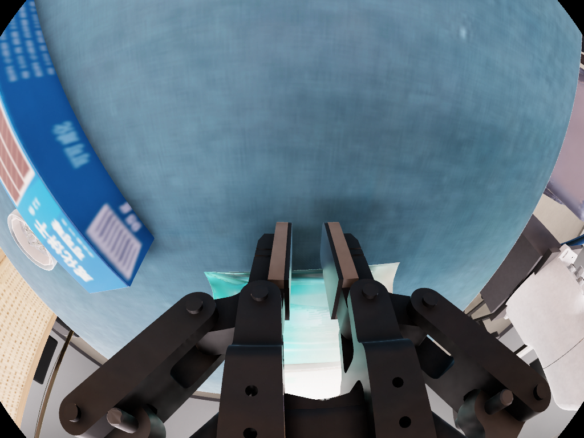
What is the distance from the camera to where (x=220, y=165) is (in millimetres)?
122

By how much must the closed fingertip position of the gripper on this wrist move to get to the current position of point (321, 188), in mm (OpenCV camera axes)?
(10, -30, 30)

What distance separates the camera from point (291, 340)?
0.11 meters

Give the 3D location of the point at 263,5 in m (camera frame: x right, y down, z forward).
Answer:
(-0.013, -0.093, 0.074)

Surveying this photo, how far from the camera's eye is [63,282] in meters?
0.20

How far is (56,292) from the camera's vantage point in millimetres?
214

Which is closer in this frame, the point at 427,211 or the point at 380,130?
the point at 380,130

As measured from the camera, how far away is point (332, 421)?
3.5cm

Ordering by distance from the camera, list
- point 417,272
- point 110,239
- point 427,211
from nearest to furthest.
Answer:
1. point 110,239
2. point 427,211
3. point 417,272

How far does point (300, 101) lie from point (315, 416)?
11.7 cm

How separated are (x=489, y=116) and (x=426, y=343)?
0.446 feet

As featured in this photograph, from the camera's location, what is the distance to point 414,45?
0.08 m

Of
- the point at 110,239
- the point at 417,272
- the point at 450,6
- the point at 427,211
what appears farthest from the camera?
the point at 417,272

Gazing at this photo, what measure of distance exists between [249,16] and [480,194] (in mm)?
184

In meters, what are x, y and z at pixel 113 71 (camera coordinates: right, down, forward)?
(-0.094, -0.077, 0.082)

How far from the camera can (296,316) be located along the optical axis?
0.11 metres

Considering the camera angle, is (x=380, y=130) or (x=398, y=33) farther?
(x=380, y=130)

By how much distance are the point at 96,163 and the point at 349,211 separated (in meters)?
0.16

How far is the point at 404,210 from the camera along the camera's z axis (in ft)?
0.47

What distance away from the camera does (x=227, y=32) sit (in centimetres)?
8.0

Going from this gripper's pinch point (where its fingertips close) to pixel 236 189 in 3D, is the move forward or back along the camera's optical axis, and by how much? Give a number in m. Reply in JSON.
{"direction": "forward", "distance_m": 0.028}

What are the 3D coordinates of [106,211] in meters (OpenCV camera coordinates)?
(-0.111, -0.004, 0.112)

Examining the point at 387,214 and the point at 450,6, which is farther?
the point at 387,214

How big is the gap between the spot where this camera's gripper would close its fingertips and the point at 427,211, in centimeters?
9.8

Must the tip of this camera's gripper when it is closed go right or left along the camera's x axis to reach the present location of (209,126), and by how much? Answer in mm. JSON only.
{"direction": "left", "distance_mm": 48}

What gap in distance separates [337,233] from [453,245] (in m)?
0.14

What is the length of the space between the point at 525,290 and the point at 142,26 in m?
0.50
